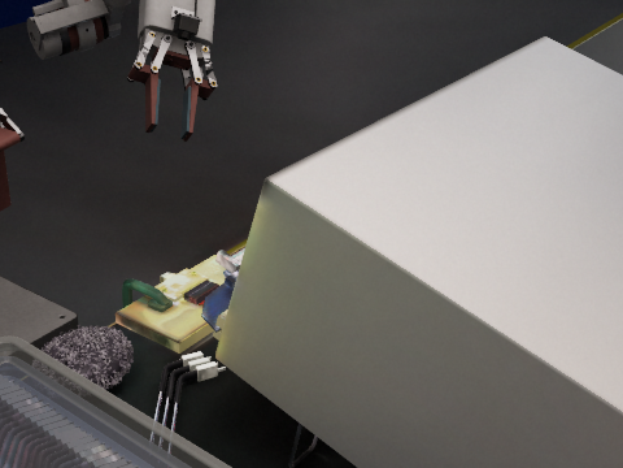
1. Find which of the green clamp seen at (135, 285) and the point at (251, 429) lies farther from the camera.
The green clamp seen at (135, 285).
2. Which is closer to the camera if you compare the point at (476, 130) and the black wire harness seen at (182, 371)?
The point at (476, 130).
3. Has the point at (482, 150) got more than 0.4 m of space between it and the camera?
Yes.
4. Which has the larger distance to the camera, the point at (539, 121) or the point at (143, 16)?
The point at (143, 16).
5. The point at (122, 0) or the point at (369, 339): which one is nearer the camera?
The point at (369, 339).
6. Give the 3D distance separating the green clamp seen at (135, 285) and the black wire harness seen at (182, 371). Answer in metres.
About 0.121 m.
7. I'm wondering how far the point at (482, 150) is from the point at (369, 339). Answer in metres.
About 0.178 m.
